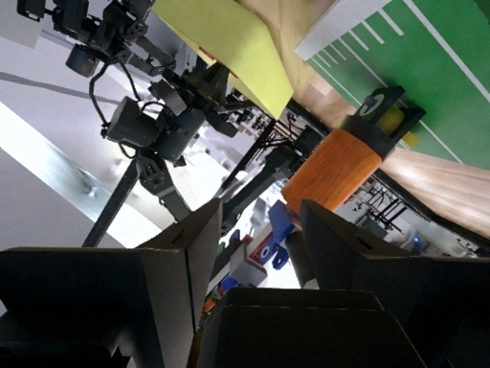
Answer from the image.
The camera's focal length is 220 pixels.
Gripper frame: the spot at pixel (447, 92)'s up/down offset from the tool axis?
up 2.1 inches
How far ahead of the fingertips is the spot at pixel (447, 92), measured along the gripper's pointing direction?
about 1.6 inches
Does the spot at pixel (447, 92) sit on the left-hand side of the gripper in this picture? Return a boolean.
false
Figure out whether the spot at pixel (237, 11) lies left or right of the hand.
left
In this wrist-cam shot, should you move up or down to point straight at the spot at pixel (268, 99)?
up
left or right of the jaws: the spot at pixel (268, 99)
right
